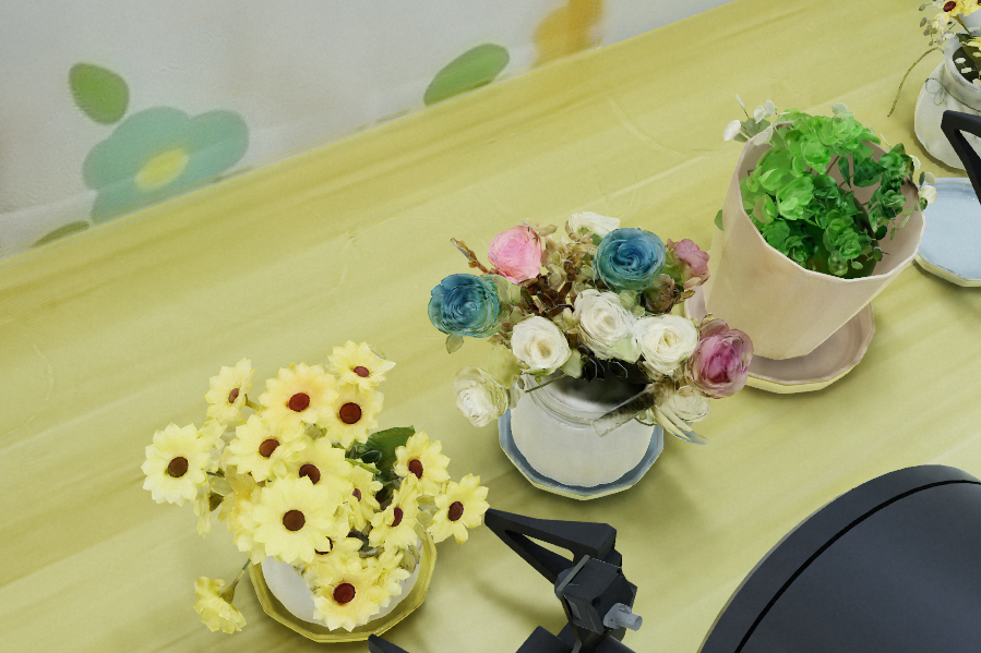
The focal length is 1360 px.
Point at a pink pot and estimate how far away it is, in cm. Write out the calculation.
Location: (803, 172)
Edges: (803, 355), (838, 102)
Span in the image = √((838 - 803)² + (355 - 102)²) = 255 px
Real span ≈ 17.0 cm
Distance from the camera = focal length × real span / span in the image = 1360 × 17.0 / 255 = 90.7 cm
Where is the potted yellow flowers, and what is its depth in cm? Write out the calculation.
Location: (359, 510)
Edges: (212, 376), (388, 613)
Span in the image = √((388 - 212)² + (613 - 376)²) = 295 px
Real span ≈ 15.3 cm
Distance from the camera = focal length × real span / span in the image = 1360 × 15.3 / 295 = 70.5 cm
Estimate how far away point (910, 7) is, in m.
1.221
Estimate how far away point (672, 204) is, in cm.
103.6
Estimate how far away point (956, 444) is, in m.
0.940
